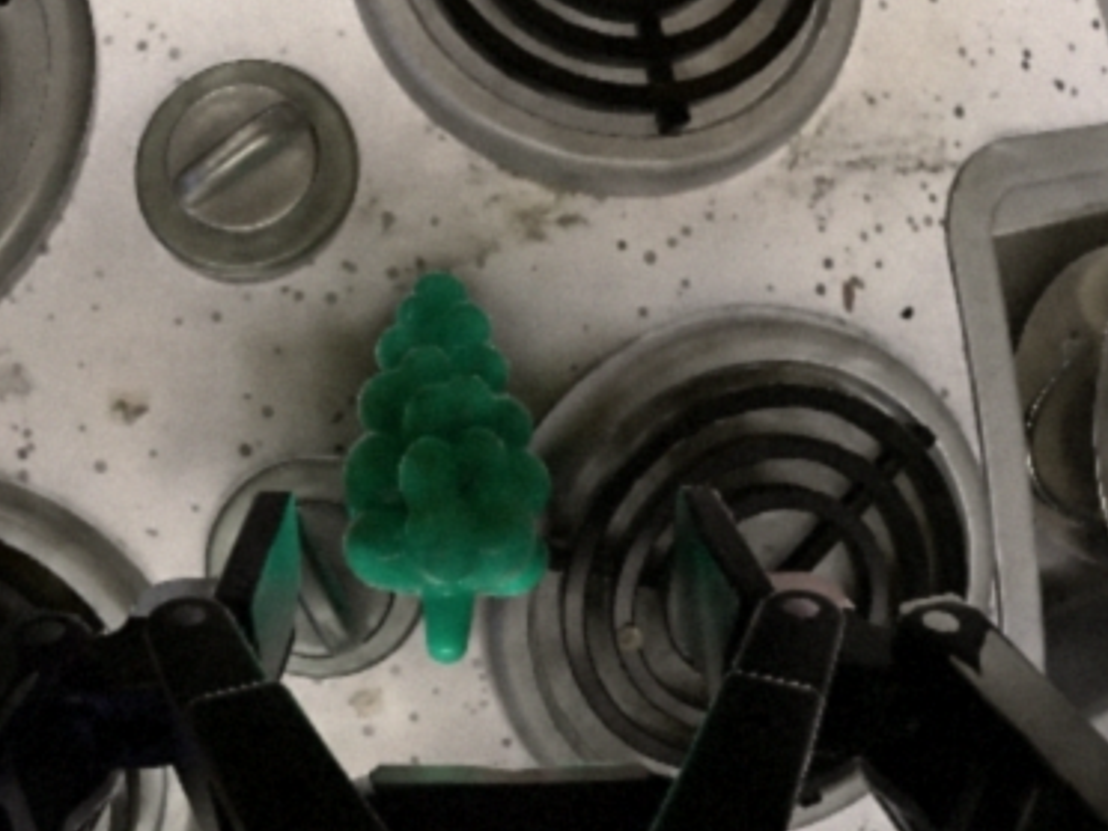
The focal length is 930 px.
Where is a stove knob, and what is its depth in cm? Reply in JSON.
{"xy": [233, 156], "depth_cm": 19.5}
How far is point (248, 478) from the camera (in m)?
0.21
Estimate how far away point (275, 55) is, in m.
0.22
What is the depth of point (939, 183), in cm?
22.0
